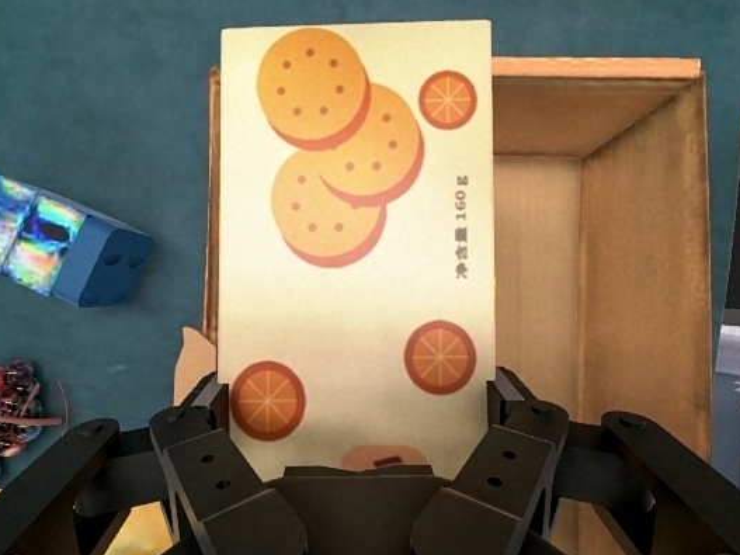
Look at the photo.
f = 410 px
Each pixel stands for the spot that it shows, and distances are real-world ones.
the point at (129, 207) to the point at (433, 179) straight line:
0.292 m
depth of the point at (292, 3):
0.332 m
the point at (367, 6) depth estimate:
0.334 m
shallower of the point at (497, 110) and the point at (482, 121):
the point at (482, 121)
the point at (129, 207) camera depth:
0.321 m
